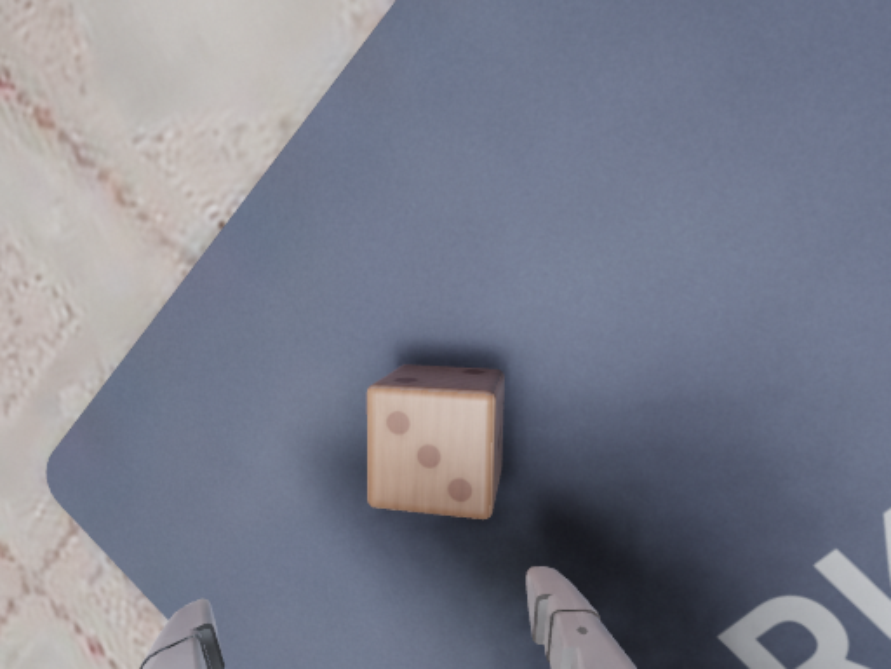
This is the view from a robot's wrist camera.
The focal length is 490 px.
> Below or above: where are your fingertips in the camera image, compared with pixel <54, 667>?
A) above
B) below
A
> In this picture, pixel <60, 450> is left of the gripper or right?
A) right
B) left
B
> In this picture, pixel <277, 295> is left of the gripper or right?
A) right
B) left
B
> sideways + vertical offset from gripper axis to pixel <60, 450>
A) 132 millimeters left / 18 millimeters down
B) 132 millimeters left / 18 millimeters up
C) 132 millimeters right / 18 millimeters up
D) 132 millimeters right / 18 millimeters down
A
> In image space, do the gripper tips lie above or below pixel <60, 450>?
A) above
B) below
B
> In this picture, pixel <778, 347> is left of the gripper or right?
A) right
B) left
A
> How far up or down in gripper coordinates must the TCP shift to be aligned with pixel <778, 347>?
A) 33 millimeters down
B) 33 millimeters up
B
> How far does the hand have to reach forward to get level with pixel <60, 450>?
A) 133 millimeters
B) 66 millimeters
B
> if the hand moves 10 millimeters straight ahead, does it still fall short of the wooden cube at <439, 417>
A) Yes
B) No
A
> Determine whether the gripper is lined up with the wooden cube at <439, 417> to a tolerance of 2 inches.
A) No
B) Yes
B
